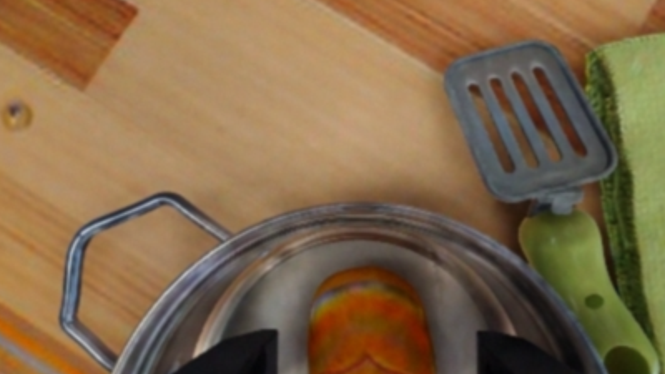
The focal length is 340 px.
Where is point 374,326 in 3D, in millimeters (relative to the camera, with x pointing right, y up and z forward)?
(10, -31, 77)

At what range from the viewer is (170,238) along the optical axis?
102 millimetres

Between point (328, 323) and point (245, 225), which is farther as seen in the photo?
point (245, 225)

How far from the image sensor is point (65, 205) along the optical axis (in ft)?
0.34

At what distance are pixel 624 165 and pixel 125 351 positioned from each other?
125 millimetres

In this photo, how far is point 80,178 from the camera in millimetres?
104

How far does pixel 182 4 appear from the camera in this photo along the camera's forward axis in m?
0.10

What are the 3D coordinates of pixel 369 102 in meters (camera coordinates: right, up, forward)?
(0.012, 0.025, 0.098)

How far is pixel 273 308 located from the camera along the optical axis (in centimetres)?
9.8

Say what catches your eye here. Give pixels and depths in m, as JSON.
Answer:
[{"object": "green handled utensil", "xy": [635, 368], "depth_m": 0.077}]

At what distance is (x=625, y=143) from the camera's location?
3.30 inches

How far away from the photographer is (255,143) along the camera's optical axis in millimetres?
101

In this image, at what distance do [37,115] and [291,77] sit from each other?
0.07 meters

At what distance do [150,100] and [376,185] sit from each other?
2.79 inches

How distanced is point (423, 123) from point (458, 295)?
49 mm

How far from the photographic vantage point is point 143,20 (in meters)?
0.10

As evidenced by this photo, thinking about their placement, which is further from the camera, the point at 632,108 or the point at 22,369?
the point at 22,369

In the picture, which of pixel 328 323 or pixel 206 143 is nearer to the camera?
pixel 328 323
